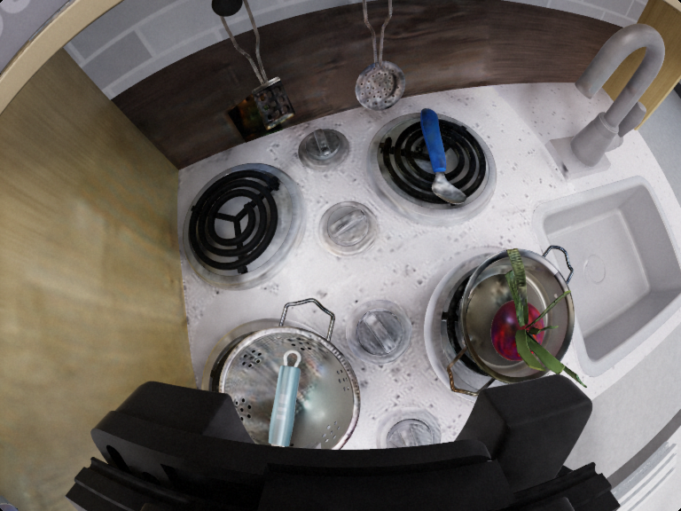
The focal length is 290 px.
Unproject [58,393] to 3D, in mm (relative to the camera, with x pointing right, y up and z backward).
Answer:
(-154, -76, -93)

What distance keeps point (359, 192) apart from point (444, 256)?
10.0 centimetres

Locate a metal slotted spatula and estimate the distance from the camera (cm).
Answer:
(274, 81), 20.4 cm

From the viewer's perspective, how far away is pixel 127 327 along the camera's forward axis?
0.171 metres

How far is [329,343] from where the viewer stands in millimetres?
181

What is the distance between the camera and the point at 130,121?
0.723ft

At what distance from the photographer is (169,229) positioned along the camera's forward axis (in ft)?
0.891

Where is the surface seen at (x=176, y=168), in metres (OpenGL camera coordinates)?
(-0.202, 0.107, -0.308)

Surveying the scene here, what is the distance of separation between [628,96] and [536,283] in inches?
8.31

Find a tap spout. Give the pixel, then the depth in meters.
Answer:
(608, 62), 0.113 meters

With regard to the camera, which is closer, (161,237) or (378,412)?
(378,412)

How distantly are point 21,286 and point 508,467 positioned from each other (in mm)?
206

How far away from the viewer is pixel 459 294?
0.217 metres

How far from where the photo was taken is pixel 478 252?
0.800 feet

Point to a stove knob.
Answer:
(383, 329)

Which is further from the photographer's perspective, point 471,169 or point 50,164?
point 471,169

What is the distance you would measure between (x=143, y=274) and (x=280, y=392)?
150 mm

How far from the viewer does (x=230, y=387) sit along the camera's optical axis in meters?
0.184

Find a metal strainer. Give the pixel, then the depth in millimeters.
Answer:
(368, 105), 230 millimeters

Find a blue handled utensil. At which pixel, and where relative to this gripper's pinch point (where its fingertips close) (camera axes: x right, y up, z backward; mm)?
(443, 188), offset (85, 159, -115)

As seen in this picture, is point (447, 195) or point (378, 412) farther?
point (447, 195)

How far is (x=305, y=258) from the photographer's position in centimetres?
26.1
